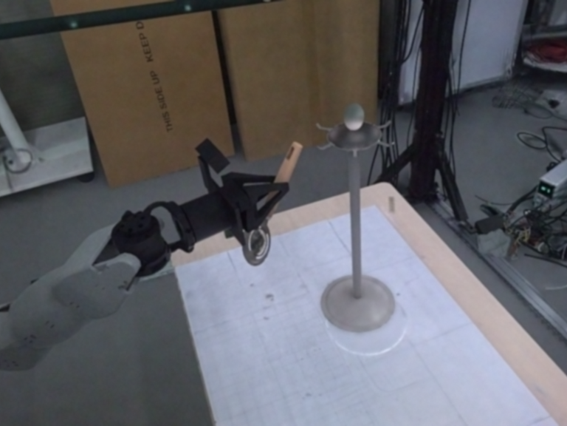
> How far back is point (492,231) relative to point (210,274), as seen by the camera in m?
Estimated 0.85m.
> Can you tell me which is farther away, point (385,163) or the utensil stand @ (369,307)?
Point (385,163), it's more distant.
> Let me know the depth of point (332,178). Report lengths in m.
Close to 2.38m.
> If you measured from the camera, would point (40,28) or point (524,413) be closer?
Point (524,413) is closer to the camera.
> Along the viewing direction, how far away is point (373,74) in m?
Depth: 2.47m.
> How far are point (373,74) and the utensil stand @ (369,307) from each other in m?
Approximately 1.76m.
